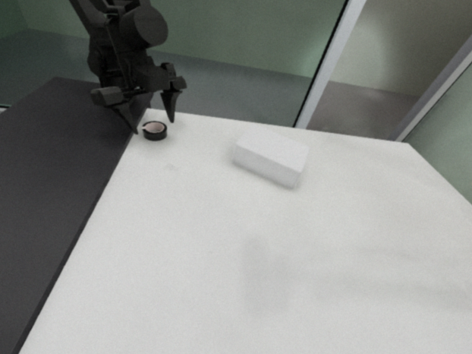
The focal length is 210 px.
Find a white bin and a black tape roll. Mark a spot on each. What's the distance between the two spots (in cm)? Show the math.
White bin: at (282, 167), depth: about 43.5 cm
Black tape roll: at (152, 137), depth: about 47.8 cm
Difference across the image: about 29.5 cm
Depth difference = 47.8 - 43.5 = 4.3 cm
Straight-line distance = sqrt(difference across the image^2 + depth difference^2) = sqrt(29.5^2 + 4.3^2) = 29.8 cm
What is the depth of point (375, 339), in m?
0.285
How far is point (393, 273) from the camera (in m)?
0.363
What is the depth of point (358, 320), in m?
0.299
